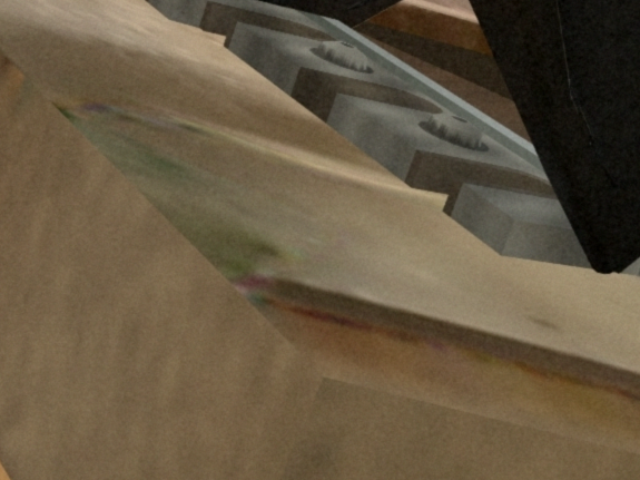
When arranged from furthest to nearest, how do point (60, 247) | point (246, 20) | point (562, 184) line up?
1. point (246, 20)
2. point (60, 247)
3. point (562, 184)

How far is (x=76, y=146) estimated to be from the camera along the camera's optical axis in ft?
0.563

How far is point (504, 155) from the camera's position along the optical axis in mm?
181

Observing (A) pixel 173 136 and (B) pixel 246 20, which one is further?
(B) pixel 246 20

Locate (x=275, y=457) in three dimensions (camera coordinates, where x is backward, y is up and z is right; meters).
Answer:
(-0.130, -0.018, -0.004)

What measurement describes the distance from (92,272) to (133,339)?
0.013 meters

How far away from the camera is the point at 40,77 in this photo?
18.9 centimetres

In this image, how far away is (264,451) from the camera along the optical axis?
0.430ft

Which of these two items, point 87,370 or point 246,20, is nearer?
point 87,370

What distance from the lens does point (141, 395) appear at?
150mm

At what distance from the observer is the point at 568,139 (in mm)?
143

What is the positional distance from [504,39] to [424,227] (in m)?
0.057

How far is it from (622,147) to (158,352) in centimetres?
4.9

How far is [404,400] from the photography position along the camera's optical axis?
12.9 centimetres

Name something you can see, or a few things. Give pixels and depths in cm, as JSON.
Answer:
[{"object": "grey slotted metal blade", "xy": [414, 141], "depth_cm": 17.1}]

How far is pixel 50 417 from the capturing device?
0.164 m

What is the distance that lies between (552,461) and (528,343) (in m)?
0.024

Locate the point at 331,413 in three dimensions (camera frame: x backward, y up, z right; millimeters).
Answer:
(-127, -14, 1)
